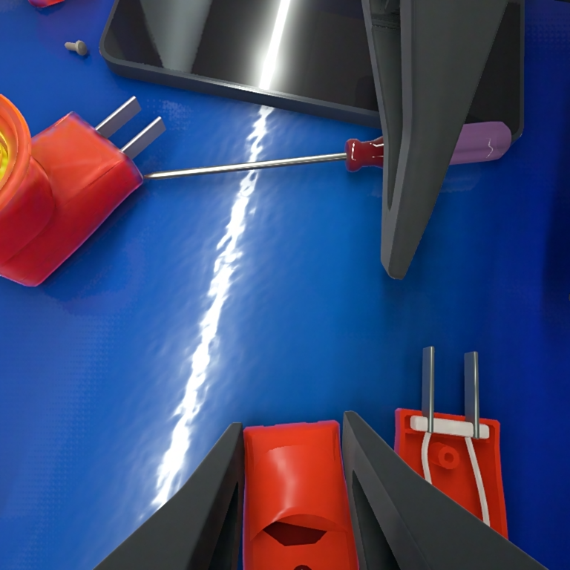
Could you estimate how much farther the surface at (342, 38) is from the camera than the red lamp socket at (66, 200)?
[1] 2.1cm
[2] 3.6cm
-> 2
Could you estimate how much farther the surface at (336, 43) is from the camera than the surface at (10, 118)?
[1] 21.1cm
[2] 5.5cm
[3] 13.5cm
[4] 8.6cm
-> 2
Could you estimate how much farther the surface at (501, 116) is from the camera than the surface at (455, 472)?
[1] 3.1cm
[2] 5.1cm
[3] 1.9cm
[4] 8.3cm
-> 1
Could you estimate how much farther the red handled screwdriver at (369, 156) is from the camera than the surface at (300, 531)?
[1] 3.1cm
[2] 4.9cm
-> 1
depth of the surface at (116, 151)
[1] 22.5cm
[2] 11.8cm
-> 2
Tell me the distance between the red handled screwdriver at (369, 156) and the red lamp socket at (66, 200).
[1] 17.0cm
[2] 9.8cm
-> 2
